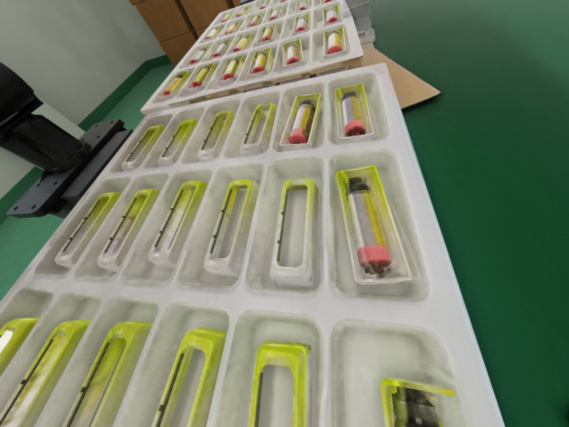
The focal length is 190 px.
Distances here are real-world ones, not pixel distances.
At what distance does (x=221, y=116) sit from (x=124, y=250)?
0.578 feet

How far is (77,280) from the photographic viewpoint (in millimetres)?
151

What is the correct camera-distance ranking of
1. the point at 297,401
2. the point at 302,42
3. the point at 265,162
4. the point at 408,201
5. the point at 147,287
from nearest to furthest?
the point at 297,401 → the point at 408,201 → the point at 147,287 → the point at 265,162 → the point at 302,42

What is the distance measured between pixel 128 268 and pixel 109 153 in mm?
268

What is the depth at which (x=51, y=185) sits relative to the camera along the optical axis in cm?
28.4

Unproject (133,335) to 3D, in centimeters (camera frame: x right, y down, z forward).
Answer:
(-8.9, 7.2, 11.8)

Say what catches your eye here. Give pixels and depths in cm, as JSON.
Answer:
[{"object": "battery case", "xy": [408, 399], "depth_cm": 7.7}, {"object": "yellow-green plastic case", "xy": [301, 390], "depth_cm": 8.5}]

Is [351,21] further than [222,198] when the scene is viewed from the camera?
Yes

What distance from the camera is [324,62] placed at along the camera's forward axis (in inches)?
8.41

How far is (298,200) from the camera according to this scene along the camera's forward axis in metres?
0.152

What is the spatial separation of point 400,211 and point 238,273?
0.371ft

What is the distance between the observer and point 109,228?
0.179 metres

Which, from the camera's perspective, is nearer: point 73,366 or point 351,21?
point 73,366

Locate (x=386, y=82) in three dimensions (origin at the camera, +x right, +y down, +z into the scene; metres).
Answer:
(0.097, -0.125, 0.169)

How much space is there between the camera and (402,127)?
0.137 meters

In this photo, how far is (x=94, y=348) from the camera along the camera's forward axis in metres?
0.127

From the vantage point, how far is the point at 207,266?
128 mm

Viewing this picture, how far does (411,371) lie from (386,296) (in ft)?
0.104
